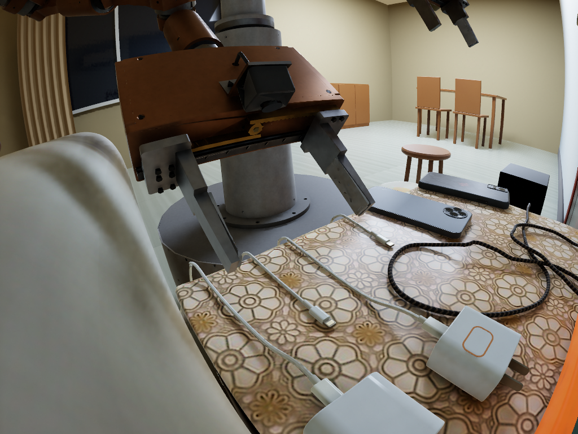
closer: the black phone at <444, 187> or the phone cable plug at <322, 315> ... the phone cable plug
closer: the blue phone at <426, 218> or the black braided cable at <438, 311> ... the black braided cable
closer: the white cable at <275, 350> or the spot at pixel <218, 323> ... the white cable at <275, 350>
closer: the spot at pixel <332, 240> or the spot at pixel <264, 398> ... the spot at pixel <264, 398>
closer: the white charger at <485, 341> or the spot at pixel <392, 196> ... the white charger at <485, 341>
closer: the spot at pixel <253, 178> or the spot at pixel <201, 315> ... the spot at pixel <201, 315>
estimated depth of the spot at pixel <384, 241> ... 0.248 m
